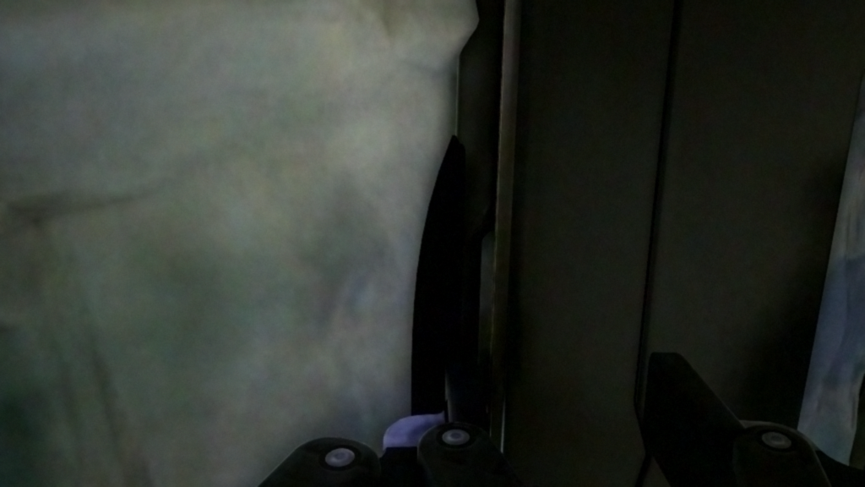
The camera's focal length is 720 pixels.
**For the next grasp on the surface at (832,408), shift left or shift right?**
I'm going with right.

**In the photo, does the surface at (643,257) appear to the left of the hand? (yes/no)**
No

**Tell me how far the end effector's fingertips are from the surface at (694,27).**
Something like 96 mm.

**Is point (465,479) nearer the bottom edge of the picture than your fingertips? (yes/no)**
Yes.

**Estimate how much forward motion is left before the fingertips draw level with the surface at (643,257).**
31 mm.

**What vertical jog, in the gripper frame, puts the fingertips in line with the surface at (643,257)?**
You'd move 23 mm up.

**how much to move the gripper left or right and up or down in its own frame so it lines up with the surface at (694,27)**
Go 37 mm right and 81 mm up.

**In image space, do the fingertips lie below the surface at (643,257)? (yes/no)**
Yes.

